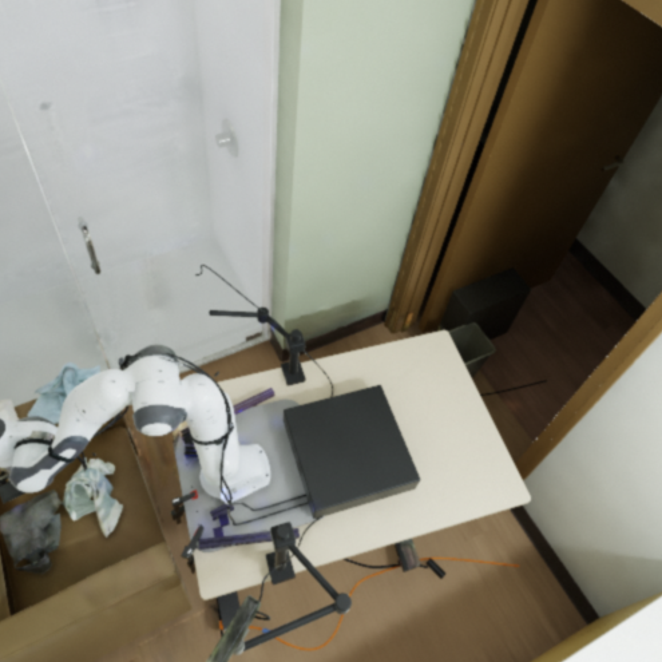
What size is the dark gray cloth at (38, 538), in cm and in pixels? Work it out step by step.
Real size ≈ 23.3 cm
Edge pixels: (23, 503), (51, 565)
Apparent size = sqrt((51 - 23)^2 + (565 - 503)^2) = 68 px
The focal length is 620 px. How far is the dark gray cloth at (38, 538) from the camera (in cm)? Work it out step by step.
Distance = focal length * real size / apparent size = 620 * 23.3 / 68 = 212.4 cm
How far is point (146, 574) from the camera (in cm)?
188.2
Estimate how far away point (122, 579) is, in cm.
186.9
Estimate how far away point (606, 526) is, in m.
2.198
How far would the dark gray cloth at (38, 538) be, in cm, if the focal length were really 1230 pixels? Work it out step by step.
Distance = focal length * real size / apparent size = 1230 * 23.3 / 68 = 421.5 cm
